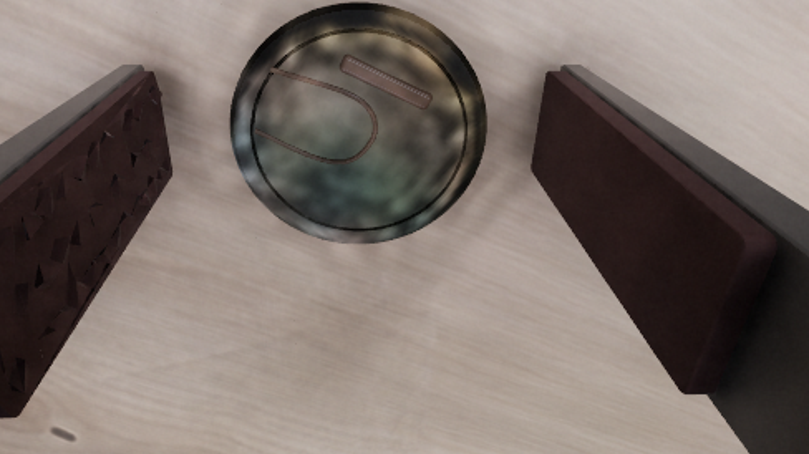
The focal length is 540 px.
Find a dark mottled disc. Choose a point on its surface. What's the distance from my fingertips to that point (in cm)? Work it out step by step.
Where the fingertips would meet: pixel (357, 122), depth ≈ 9.7 cm
Dark mottled disc: pixel (373, 168), depth ≈ 10.5 cm
Ahead = object depth - fingertip depth = 10.5 - 9.7 = 0.8 cm
Right of the fingertips ≈ 0.3 cm
Down from the fingertips ≈ 0.8 cm
Total distance = sqrt(ahead^2 + right^2 + down^2) = sqrt(0.8^2 + 0.3^2 + 0.8^2) = 1.2 cm
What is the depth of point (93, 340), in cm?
12.6
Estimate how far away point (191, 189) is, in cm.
10.9
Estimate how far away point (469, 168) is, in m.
0.11
